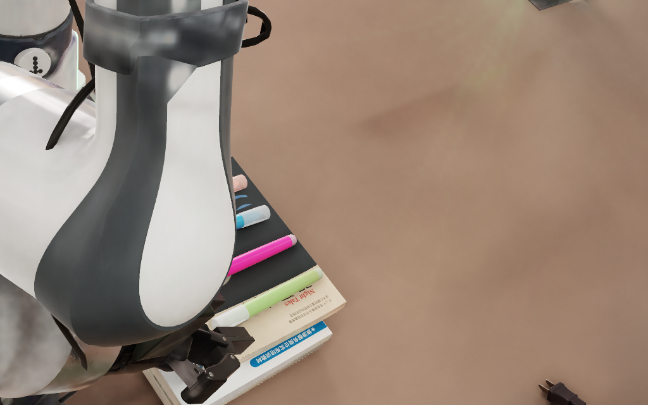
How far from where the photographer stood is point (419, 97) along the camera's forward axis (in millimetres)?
1117

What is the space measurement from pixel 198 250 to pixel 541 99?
38.81 inches

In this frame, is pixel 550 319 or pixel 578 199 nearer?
pixel 550 319

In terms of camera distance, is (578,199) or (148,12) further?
(578,199)

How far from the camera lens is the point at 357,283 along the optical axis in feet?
2.825

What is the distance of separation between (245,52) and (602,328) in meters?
0.584

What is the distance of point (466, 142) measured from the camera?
1.087m

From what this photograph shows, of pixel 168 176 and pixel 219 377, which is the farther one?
pixel 219 377

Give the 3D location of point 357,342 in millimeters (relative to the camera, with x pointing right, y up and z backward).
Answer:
(36, -147, -811)

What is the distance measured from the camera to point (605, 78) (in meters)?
1.327

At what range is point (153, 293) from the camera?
0.326 m

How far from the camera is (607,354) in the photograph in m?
0.919

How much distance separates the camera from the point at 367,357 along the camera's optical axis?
31.62 inches

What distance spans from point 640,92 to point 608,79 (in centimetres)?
6.2

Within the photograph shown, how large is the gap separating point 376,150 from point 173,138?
0.711 m

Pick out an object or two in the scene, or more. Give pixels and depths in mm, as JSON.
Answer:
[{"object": "pink marker", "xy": [276, 249], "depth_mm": 777}, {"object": "book", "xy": [153, 378], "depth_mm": 696}, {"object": "green marker", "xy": [277, 292], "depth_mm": 741}]

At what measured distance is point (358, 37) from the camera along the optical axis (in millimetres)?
1161

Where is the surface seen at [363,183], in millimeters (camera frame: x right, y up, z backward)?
(50, 24, -966)
